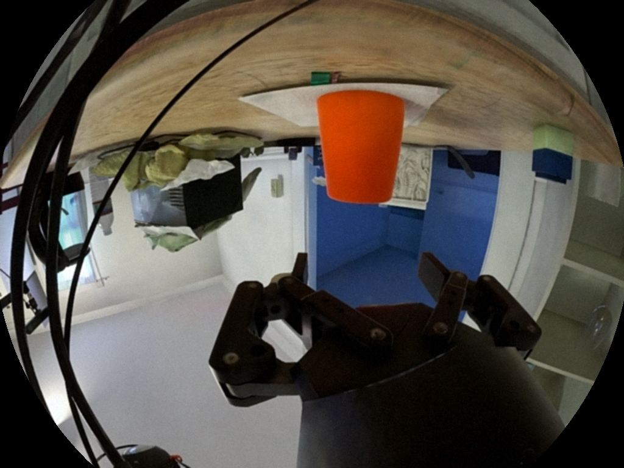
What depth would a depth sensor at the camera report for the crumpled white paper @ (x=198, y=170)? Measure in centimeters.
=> 32.1 cm
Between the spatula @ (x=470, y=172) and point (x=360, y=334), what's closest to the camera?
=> Point (x=360, y=334)
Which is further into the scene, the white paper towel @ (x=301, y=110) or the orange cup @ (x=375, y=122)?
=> The white paper towel
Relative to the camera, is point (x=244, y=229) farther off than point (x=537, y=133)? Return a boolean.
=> True
